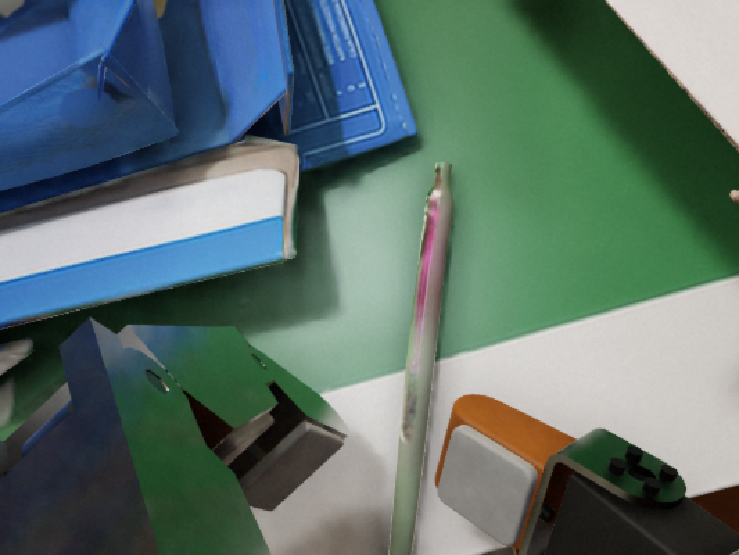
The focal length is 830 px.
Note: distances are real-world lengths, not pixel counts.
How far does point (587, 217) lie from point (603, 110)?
0.035 meters

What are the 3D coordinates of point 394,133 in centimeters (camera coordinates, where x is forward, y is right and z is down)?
(25.9, 0.8, -4.5)

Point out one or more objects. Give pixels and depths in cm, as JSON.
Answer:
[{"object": "thin rod", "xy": [422, 394], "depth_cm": 24.4}]

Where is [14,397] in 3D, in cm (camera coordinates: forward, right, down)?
(26.7, -11.3, 3.8)

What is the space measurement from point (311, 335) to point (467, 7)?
0.391ft

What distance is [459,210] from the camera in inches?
10.31

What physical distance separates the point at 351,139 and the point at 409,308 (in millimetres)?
55

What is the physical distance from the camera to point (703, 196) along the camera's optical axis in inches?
9.99

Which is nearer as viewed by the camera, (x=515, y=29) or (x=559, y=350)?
(x=559, y=350)

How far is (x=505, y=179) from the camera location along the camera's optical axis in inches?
10.31

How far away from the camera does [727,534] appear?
0.578ft

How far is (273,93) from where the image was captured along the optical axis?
22.9 centimetres

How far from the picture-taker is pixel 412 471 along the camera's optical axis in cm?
24.1

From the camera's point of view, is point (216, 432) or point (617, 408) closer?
point (216, 432)

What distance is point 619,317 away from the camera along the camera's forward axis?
25.0 cm

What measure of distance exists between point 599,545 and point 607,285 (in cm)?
9.2

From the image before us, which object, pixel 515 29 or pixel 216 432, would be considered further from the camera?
pixel 515 29

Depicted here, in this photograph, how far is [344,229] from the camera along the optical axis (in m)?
0.265
